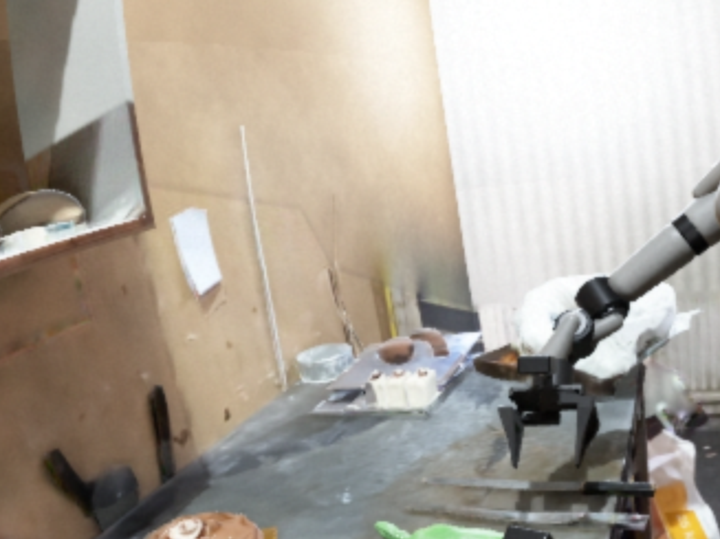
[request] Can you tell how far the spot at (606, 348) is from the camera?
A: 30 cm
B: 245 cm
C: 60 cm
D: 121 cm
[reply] D: 121 cm
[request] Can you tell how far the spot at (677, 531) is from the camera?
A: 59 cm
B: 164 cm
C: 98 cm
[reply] B: 164 cm
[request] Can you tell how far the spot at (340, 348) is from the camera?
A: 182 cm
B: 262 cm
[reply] A: 182 cm
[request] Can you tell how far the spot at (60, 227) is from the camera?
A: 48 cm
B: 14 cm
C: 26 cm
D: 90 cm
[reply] D: 90 cm
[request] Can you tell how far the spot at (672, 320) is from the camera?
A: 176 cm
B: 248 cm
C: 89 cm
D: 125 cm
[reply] D: 125 cm
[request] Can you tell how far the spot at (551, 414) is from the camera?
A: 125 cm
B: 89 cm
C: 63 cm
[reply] B: 89 cm
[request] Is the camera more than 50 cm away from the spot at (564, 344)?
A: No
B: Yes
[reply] B: Yes
